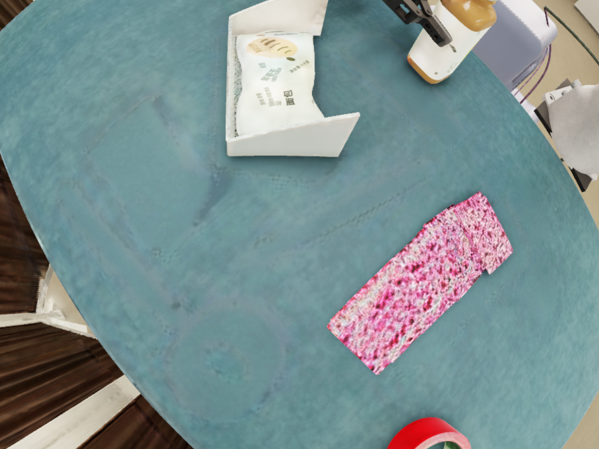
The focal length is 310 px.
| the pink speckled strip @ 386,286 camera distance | 34 centimeters. |
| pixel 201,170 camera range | 34 centimeters. |
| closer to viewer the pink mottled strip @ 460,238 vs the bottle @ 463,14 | The bottle. |
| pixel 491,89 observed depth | 41 centimeters. |
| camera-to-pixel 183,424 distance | 29 centimeters. |
